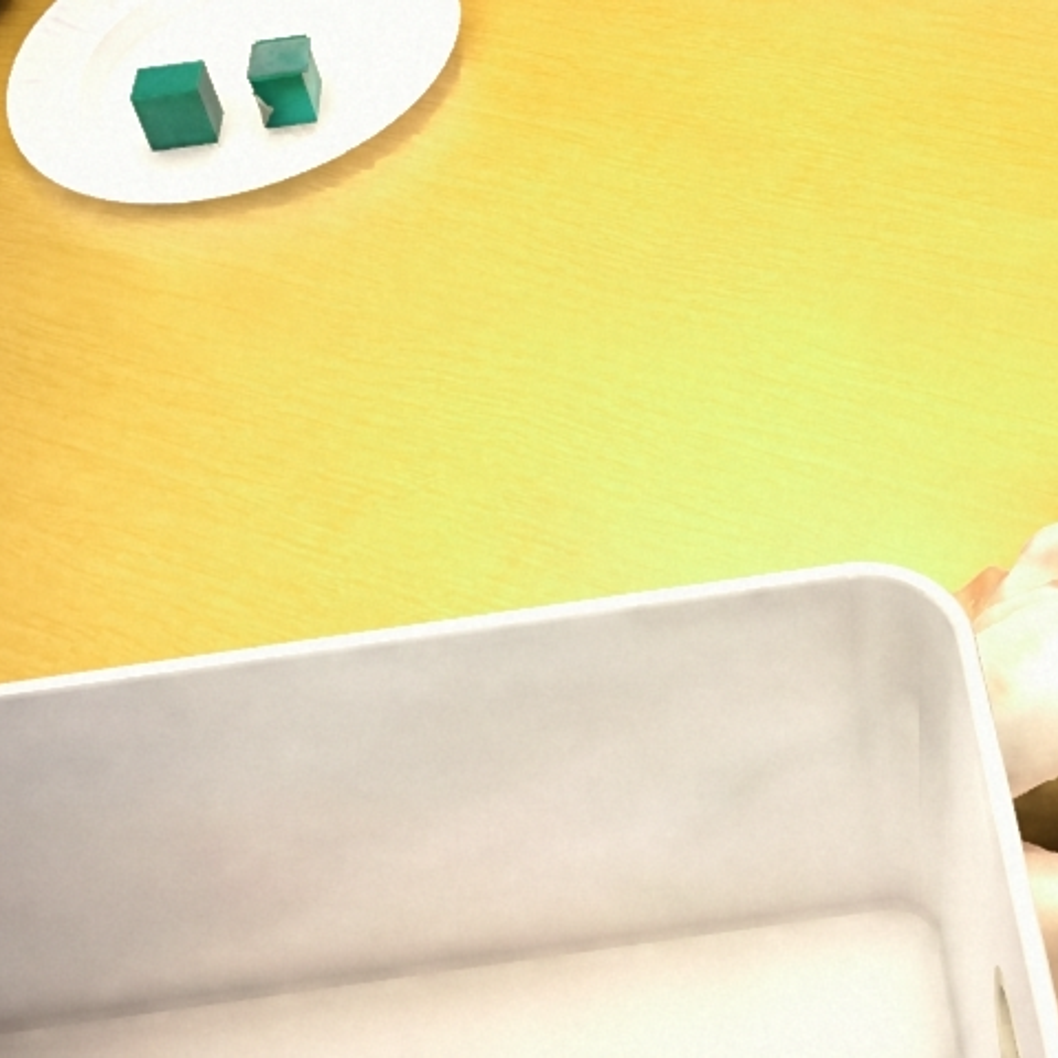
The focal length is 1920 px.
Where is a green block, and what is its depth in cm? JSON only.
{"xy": [162, 104], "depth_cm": 90.6}
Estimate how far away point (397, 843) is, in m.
0.563
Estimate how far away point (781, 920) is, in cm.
61.0
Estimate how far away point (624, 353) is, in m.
0.801
